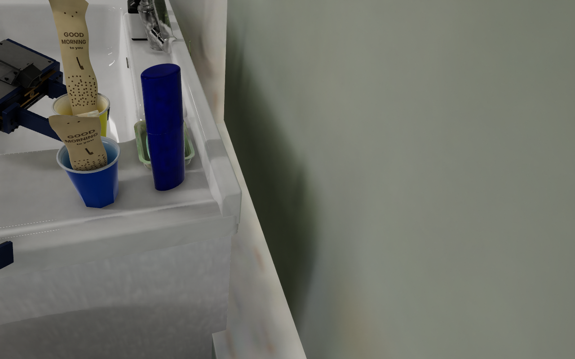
Input: what is distance between the toothbrush sachet seen at (87, 133) and the blue cup seen at (99, 190)
Report lengths in inches. A rough figure will do. Spell it out.
Output: Four inches.
Input: The toothbrush sachet seen at (87, 133) is how far from the camera? Report lengths in inches. A rough figure will do. Spell it out.
Output: Eighteen inches.
Input: What's the depth to the spot at pixel (77, 83)? Report lengths in inches. A rough figure will do. Spell it out.
Output: Twenty-three inches.
Input: Along the viewing direction, how far away is the dark blue container seen at (161, 93)? Report lengths in inches. A rough figure will do. Spell it out.
Output: Twenty inches.
Input: closer to camera: the blue cup seen at (99, 190) or the spot at pixel (66, 124)?
Output: The spot at pixel (66, 124).
Input: How far does the camera sit from the spot at pixel (68, 22)? Report lengths in inches. A rough figure will do. Spell it out.
Output: Twenty-two inches.
Input: I need to know if the spot at pixel (185, 137) is closer than 12 inches to the camera. (Y/N)
Output: N.
